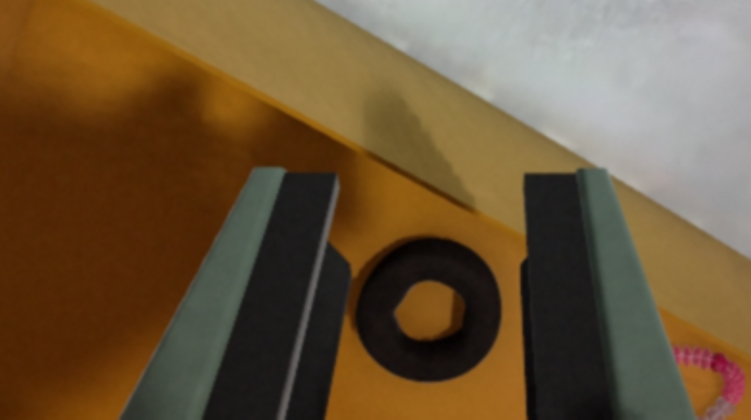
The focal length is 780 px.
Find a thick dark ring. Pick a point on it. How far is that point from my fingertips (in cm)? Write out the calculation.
Where the fingertips would meet: at (432, 232), depth ~ 11.7 cm
Thick dark ring: at (404, 263), depth ~ 22.2 cm
Forward = object depth - fingertip depth = 22.2 - 11.7 = 10.5 cm
Right of the fingertips ~ -1.5 cm
Down from the fingertips ~ 2.1 cm
Distance = sqrt(forward**2 + right**2 + down**2) = sqrt(10.5**2 + (-1.5)**2 + 2.1**2) = 10.8 cm
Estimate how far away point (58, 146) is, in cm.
21.9
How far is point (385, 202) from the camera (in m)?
0.226
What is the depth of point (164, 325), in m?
0.246
